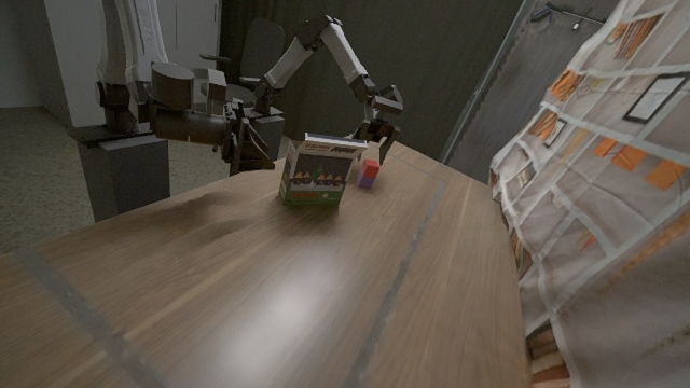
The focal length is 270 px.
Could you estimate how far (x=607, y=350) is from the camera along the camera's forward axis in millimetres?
367

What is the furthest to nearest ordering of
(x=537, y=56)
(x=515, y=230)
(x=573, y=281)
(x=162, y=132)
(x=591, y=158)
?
(x=537, y=56) → (x=515, y=230) → (x=591, y=158) → (x=573, y=281) → (x=162, y=132)

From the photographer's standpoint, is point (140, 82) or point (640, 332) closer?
point (640, 332)

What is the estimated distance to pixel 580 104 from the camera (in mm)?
838

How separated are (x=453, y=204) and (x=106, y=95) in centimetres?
101.1

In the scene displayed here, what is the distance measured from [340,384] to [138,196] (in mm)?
723

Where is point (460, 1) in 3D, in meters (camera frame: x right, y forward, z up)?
(0.847, 1.944, 1.406)

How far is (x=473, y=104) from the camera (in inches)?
82.71

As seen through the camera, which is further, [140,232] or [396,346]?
[140,232]

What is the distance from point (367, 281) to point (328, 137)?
0.302 m

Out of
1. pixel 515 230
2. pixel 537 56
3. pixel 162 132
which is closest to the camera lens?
pixel 162 132

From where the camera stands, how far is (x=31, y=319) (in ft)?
1.034

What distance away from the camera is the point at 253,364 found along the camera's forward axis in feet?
1.137

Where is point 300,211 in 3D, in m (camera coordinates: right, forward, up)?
(-0.108, 0.642, -0.043)

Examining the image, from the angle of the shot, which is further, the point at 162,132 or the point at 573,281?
the point at 573,281

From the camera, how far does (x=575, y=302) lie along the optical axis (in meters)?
0.458

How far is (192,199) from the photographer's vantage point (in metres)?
0.563

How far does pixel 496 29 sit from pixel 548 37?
1.111ft

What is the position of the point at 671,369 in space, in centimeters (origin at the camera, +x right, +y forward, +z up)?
(35.4, 28.8, -19.0)

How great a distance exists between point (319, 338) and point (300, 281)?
10.5cm

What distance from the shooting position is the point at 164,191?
31.42 inches

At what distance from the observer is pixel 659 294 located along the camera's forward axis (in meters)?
0.340

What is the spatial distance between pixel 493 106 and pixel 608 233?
6.395 ft
